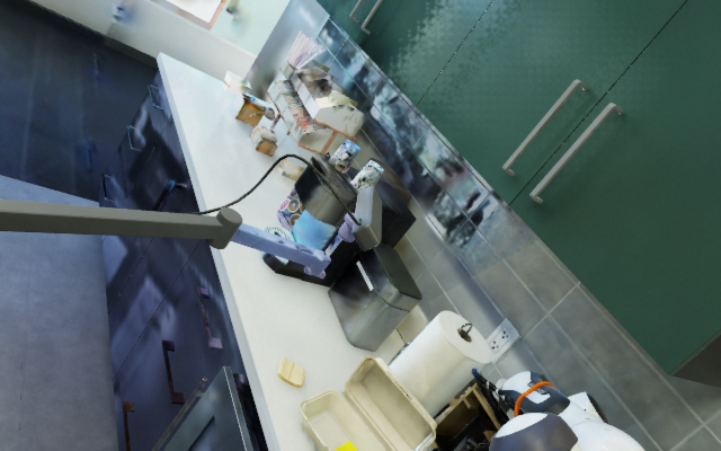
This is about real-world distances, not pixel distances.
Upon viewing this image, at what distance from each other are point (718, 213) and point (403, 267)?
2.882 feet

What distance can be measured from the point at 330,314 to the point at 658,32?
1.061 meters

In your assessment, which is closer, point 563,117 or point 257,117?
point 563,117

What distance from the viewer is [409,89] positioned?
154.8 cm

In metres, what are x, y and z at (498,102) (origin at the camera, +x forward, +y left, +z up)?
(1.293, -0.317, 0.284)

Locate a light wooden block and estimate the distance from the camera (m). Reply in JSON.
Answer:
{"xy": [291, 370], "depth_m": 1.311}

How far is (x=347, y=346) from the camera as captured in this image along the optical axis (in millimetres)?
1546

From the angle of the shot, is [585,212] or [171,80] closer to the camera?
[585,212]

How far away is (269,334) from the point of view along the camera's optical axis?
1.385 meters

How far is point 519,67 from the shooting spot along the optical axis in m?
1.273

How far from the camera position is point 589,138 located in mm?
1093

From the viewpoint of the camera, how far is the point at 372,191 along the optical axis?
87.9 centimetres

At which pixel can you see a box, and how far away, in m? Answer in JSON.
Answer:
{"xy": [243, 105], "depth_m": 2.378}

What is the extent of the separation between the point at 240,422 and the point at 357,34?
123.8 cm

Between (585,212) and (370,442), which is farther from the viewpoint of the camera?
(370,442)

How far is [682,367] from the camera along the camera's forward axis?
0.883m

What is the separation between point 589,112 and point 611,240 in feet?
0.889

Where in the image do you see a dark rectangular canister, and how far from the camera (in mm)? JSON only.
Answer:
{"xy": [377, 320], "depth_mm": 1526}

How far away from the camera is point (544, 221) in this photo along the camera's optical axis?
1119 mm

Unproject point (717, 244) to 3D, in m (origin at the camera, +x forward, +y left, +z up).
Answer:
(0.878, -0.557, -0.029)
